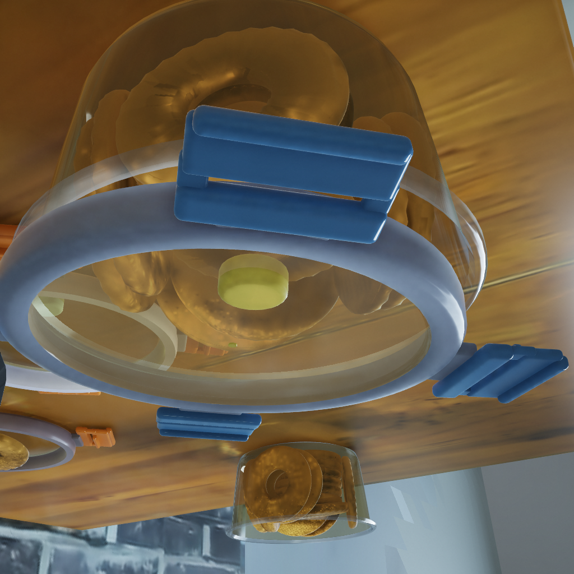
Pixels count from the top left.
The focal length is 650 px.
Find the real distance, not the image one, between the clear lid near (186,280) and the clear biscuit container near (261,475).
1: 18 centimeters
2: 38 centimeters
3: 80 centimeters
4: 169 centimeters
2

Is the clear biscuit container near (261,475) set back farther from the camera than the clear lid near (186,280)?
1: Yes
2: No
1

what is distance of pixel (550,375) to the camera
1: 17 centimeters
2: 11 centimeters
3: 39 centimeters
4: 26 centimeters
1

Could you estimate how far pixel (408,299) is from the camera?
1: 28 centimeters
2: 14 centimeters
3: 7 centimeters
2

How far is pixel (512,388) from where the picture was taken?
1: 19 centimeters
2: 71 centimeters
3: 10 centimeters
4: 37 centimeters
1

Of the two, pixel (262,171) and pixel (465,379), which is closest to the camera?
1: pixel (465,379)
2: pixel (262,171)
2

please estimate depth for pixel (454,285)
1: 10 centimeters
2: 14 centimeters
2

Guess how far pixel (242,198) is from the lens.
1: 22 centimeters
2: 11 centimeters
2

